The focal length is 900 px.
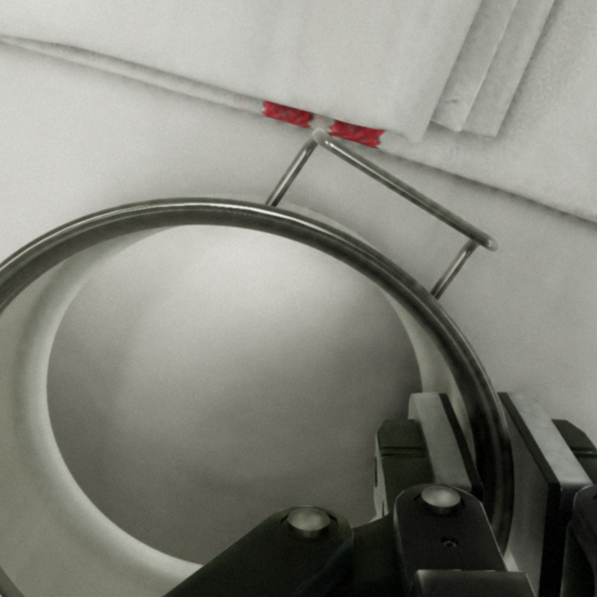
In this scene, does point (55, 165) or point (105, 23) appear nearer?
point (105, 23)

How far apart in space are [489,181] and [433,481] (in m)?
0.072

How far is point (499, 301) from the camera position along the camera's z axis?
0.195 meters

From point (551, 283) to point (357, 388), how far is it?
5.0 centimetres

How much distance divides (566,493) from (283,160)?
0.299 ft

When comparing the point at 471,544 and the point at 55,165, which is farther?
the point at 55,165

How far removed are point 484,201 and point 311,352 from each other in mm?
49

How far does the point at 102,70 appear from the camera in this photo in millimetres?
180

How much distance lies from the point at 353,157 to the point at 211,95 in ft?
0.198

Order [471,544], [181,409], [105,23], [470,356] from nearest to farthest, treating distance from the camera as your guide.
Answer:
1. [471,544]
2. [470,356]
3. [105,23]
4. [181,409]

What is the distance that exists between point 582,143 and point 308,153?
6.9cm

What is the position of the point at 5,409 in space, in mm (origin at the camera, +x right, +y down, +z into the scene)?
(-57, 22, 176)

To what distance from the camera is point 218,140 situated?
7.33 inches

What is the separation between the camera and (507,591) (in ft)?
0.310

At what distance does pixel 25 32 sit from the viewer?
0.533 ft

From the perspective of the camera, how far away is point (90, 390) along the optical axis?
7.20 inches

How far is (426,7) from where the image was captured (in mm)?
142

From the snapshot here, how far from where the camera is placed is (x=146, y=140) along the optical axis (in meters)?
0.186

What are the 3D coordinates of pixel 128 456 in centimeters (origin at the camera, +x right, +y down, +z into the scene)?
(-3.5, 3.3, 18.7)

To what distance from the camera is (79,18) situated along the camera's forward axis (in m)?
0.162

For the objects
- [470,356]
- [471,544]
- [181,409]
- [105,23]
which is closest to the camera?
[471,544]

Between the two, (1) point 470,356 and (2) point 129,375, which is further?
(2) point 129,375

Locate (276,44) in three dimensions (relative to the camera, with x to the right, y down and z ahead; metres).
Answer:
(-0.004, -0.046, 0.162)
